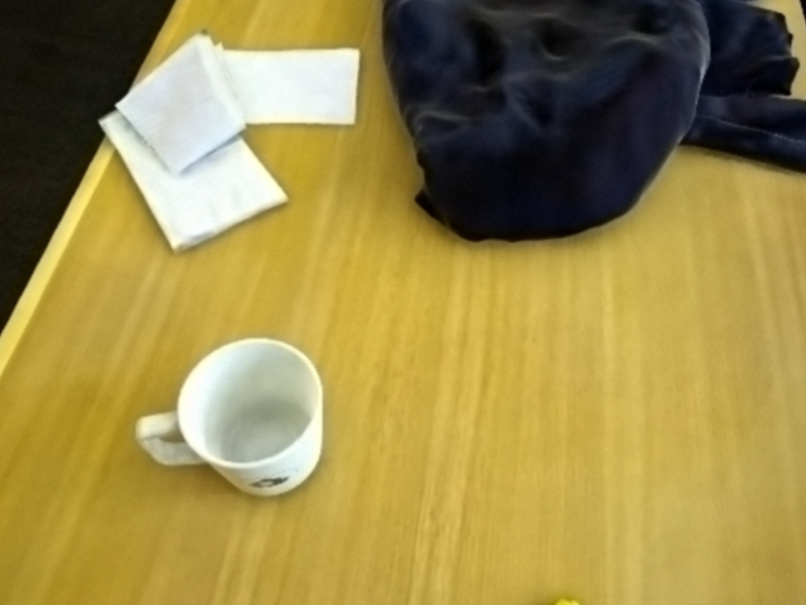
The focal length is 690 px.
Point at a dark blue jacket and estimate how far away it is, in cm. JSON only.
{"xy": [508, 98], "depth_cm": 64.6}
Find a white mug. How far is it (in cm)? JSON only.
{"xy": [264, 411], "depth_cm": 54.1}
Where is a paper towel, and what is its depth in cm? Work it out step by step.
Pixel: (181, 130)
Opposite edges: (150, 146), (231, 75)
Apparent size = √((231 - 150)² + (146 - 75)²) = 108 px
Real size ≈ 11.3 cm
Depth = focal length · real size / apparent size = 690 · 11.3 / 108 = 72.2 cm
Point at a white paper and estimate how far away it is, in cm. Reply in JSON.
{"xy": [206, 184], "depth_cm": 66.8}
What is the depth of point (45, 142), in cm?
173.3
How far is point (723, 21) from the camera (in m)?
0.741
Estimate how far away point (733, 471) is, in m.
0.529
